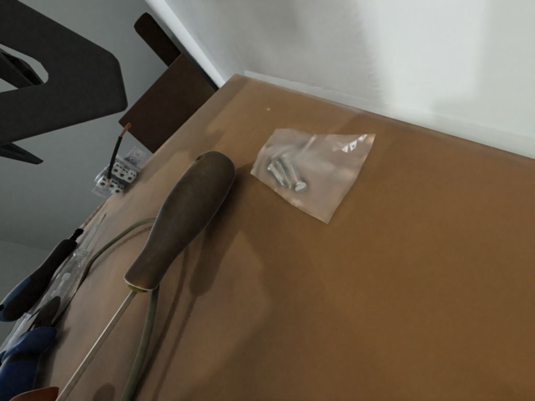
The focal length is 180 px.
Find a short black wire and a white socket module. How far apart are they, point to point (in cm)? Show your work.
Short black wire: at (119, 142), depth ~ 23.6 cm
White socket module: at (125, 170), depth ~ 26.0 cm
Offset in the image plane ~ 3.5 cm
Depth offset = 26.0 - 23.6 = 2.4 cm
Straight-line distance = sqrt(offset in the image plane**2 + depth offset**2) = sqrt(3.5**2 + 2.4**2) = 4.2 cm
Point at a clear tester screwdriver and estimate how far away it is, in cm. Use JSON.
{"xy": [59, 289], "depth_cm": 17.9}
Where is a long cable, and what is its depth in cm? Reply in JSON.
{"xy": [131, 381], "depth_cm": 7.3}
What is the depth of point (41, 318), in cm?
14.8
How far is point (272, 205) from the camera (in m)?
0.087
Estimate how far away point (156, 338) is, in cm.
8.4
